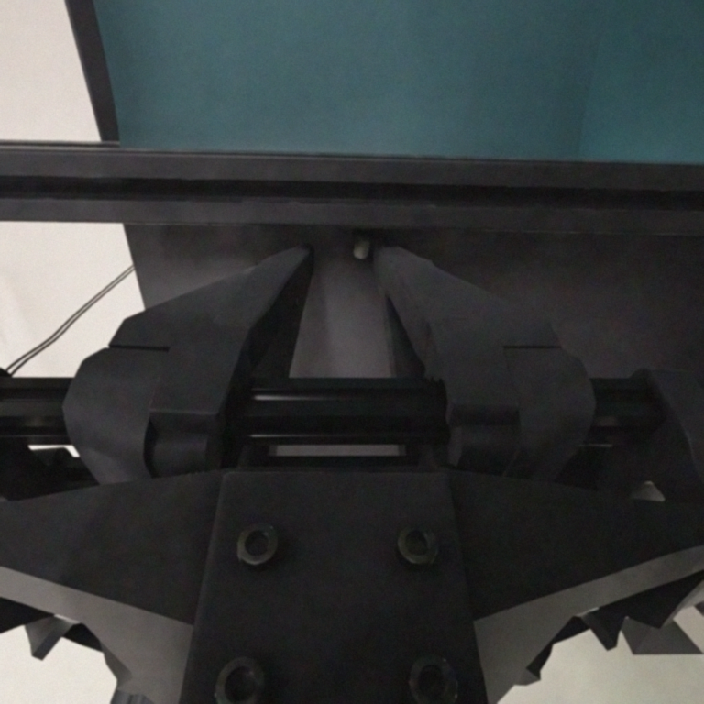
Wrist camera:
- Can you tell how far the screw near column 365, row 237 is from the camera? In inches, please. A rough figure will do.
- I'd estimate 6 inches.
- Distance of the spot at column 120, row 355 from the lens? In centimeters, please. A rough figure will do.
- It's roughly 8 centimeters from the lens.
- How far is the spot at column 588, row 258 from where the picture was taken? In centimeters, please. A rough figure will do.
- Roughly 16 centimeters from the viewpoint.
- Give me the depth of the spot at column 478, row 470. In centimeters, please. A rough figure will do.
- Roughly 8 centimeters from the viewpoint.
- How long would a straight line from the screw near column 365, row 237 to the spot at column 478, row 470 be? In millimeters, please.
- roughly 92 millimeters
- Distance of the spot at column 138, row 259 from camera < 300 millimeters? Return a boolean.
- True
